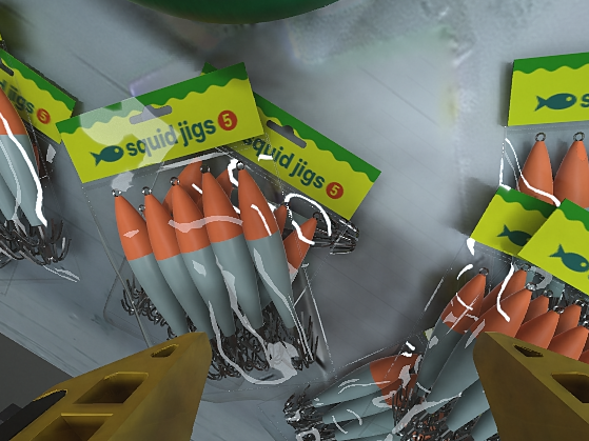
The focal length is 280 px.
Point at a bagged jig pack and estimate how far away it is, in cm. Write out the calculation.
Pixel: (175, 155)
Edges: (148, 91), (248, 399)
Apparent size = √((248 − 148)² + (399 − 91)²) = 324 px
Physical size ≈ 15.6 cm
Distance = focal length × physical size ÷ apparent size = 280 × 15.6 ÷ 324 = 13.5 cm
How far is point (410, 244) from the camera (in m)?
0.164
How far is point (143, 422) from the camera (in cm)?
6.4
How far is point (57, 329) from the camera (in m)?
0.217
